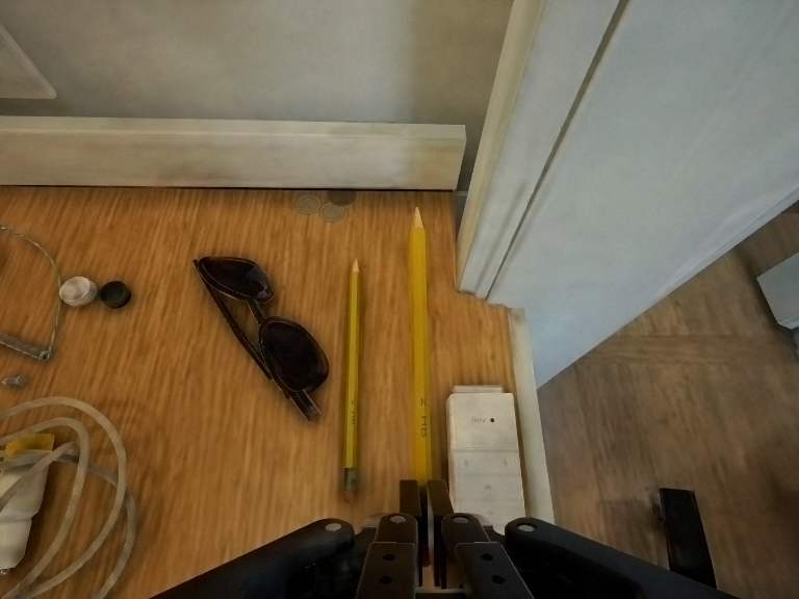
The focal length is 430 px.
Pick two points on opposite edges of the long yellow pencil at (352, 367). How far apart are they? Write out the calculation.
Actual size ≈ 17.2 cm
Endpoints: (348, 503), (356, 258)
Apparent size = √((356 − 348)² + (503 − 258)²) = 245 px
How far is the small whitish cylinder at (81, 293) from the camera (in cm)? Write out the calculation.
Actual size ≈ 2.2 cm
Endpoints: (65, 282), (91, 300)
Apparent size = √((91 − 65)² + (300 − 282)²) = 32 px
Depth = focal length × actual size ÷ apparent size = 430 × 2.2 ÷ 32 = 29.6 cm
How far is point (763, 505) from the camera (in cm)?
95.0
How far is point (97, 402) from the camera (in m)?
0.29
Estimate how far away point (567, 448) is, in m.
0.99
